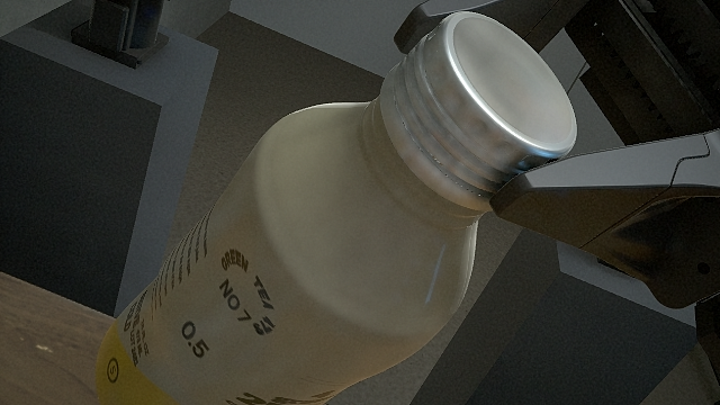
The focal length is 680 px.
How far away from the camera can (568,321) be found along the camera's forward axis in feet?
1.98

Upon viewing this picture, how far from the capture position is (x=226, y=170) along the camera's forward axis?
2.04 metres

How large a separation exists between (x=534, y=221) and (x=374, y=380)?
1.50m

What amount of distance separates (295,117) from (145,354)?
3.64 inches

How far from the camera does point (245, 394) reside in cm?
18.4

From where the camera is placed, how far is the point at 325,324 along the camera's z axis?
15.0 centimetres

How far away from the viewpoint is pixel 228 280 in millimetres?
167

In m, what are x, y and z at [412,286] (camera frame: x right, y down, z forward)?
(0.012, 0.019, 0.152)

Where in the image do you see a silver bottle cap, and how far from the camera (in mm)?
[482, 110], 126 mm

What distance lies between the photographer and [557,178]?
0.13 metres

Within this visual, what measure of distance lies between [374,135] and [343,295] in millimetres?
35

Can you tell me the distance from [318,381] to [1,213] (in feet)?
1.89

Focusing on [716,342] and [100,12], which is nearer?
[716,342]

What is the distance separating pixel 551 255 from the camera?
24.05 inches

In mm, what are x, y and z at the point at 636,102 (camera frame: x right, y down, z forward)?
(80, -29, 197)

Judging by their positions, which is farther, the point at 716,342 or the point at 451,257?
the point at 716,342

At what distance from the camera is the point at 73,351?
34.4 centimetres

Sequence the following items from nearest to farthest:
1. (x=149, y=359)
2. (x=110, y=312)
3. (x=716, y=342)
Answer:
1. (x=716, y=342)
2. (x=149, y=359)
3. (x=110, y=312)
